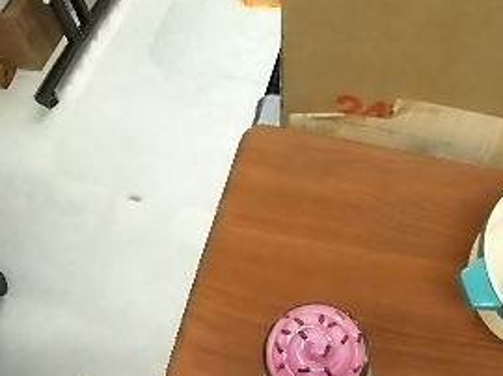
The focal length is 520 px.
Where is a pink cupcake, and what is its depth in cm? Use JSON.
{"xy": [330, 363], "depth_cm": 21.0}
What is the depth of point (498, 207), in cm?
35.1
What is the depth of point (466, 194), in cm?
42.4
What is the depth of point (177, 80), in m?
1.421
